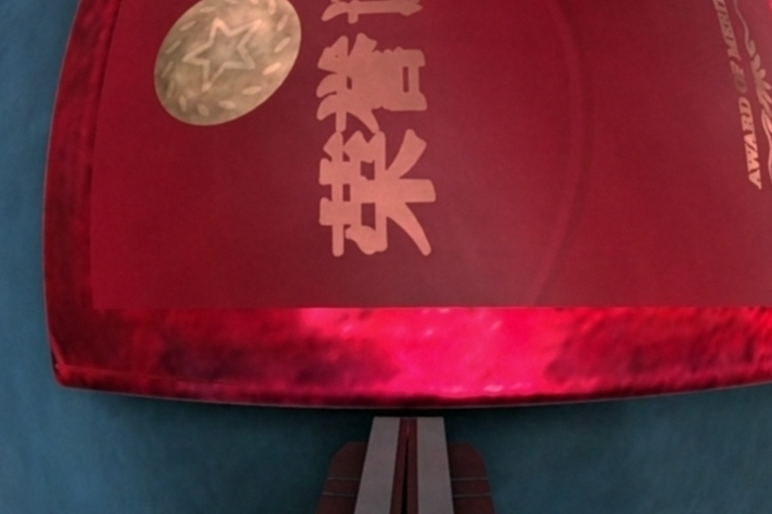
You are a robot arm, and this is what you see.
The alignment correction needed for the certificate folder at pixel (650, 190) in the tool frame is 4.9 centimetres right and 5.5 centimetres up.
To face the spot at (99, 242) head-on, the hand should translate 7.0 centimetres left and 4.6 centimetres up.
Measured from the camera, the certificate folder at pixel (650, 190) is 7.5 centimetres away.
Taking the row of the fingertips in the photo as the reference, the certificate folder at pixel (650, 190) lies above it.
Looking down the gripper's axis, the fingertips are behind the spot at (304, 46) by 2.1 centimetres.
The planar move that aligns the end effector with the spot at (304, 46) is 2.1 centimetres left and 8.3 centimetres up.
